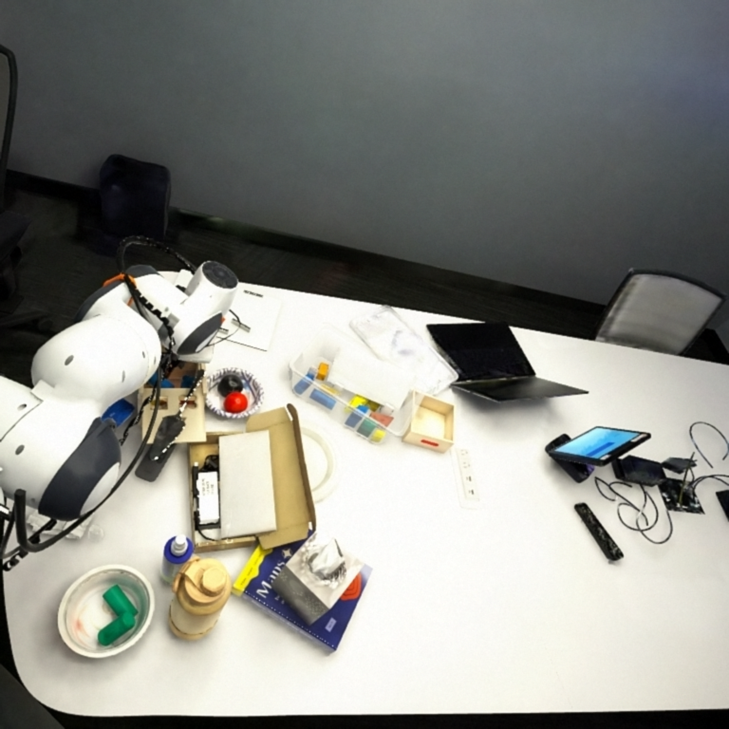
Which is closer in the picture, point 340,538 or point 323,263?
point 340,538

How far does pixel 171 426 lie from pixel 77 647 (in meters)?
0.417

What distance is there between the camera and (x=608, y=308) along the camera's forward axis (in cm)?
199.4

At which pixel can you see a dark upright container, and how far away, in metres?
(148, 189), 2.366 metres

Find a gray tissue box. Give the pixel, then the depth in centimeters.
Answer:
[311, 594], 98.1 centimeters

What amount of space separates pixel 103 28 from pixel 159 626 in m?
2.142

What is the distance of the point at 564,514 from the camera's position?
1.497m

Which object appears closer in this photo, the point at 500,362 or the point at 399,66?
the point at 500,362

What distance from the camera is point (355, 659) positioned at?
1.095 metres

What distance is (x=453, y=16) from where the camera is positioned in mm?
2090

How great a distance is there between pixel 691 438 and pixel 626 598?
2.328 ft

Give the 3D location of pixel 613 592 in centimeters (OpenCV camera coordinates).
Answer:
(65.1, 59.7, 140.0)

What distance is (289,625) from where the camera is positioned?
3.503 ft

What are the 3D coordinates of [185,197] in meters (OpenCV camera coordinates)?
(-0.888, -0.827, 2.657)

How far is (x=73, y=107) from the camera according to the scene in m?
2.271

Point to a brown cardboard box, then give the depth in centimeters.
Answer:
(302, 512), 114.6 centimeters

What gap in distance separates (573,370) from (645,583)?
723mm

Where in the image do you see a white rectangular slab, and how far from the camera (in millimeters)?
(239, 478), 1180 millimeters

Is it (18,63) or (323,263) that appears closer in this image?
(18,63)

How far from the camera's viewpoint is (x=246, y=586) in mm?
1064

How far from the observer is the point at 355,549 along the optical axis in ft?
4.049

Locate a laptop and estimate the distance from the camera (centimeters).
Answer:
(497, 349), 179.8 centimeters
